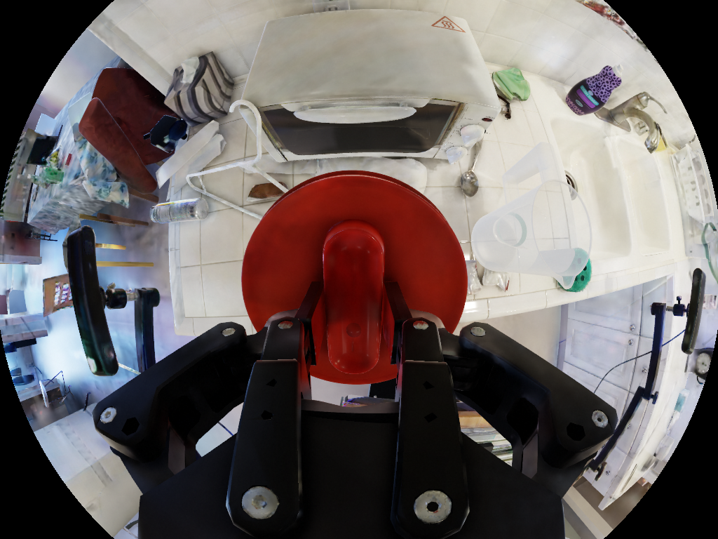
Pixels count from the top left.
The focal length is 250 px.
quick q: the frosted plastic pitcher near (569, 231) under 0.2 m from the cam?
No.

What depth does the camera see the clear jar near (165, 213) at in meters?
0.426 m.

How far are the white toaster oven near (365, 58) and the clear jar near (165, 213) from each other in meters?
0.494 m.

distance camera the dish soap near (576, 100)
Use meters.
0.392 m.

